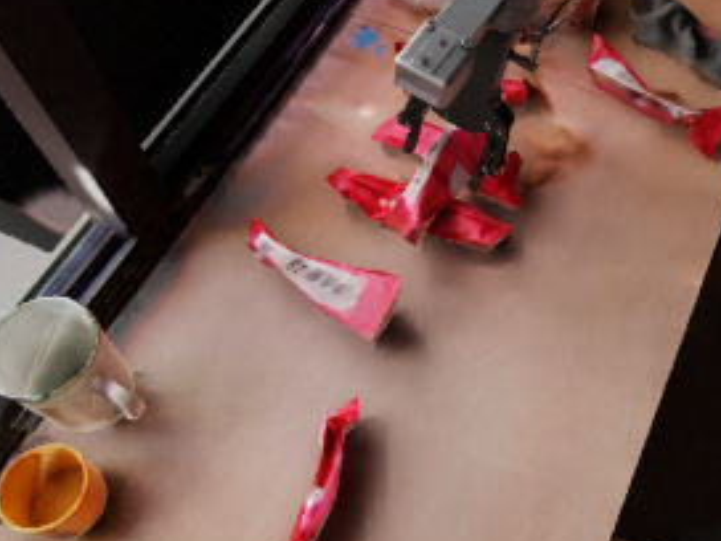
What's the range from the camera to the mug near (x=22, y=356)?
1. 209.5 centimetres 2. 116.1 centimetres 3. 378.0 centimetres 4. 64.3 centimetres
4. 64.3 centimetres
Please identify which of pixel (x=650, y=491) and the orange cup near (x=72, y=486) is nearest the camera.
1. the orange cup near (x=72, y=486) 2. pixel (x=650, y=491)
1. the orange cup near (x=72, y=486)
distance camera pixel (x=35, y=356)
1. 65.6 centimetres 2. 45.5 centimetres
1. 65.6 centimetres
Is pixel (x=107, y=316) further away from the camera than pixel (x=695, y=529)?
1. No 2. Yes
1. No
